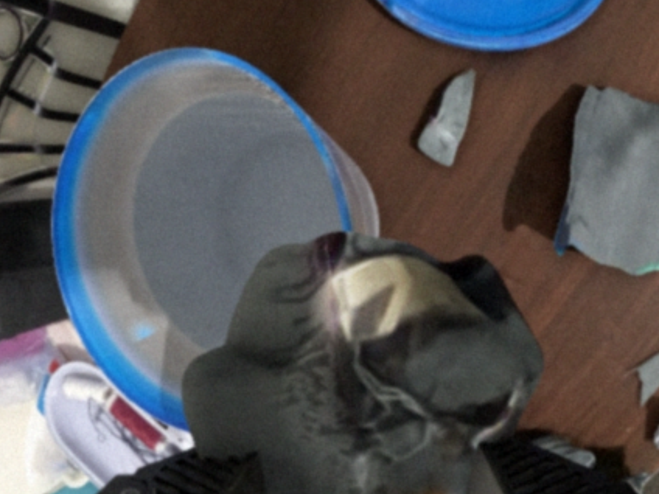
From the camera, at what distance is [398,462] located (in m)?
0.093

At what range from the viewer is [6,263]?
272 mm

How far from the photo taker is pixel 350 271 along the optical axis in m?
0.092

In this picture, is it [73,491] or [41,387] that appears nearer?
[41,387]

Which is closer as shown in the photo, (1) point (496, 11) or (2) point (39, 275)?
(1) point (496, 11)

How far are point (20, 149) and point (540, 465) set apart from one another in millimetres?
493

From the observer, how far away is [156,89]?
7.51 inches

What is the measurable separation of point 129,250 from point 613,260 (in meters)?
0.308

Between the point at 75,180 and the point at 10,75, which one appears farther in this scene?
the point at 10,75

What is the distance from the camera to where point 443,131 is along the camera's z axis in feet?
0.814

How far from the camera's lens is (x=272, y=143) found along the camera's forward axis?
0.295 metres

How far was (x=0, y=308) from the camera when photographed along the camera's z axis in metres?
0.265

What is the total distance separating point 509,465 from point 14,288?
1.148 ft

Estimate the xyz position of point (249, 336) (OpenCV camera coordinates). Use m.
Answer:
(-0.023, 0.026, 0.116)

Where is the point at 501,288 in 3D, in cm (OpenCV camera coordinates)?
(4.3, 1.1, 9.9)

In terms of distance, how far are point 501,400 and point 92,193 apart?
230 mm

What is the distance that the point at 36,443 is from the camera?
37.7cm
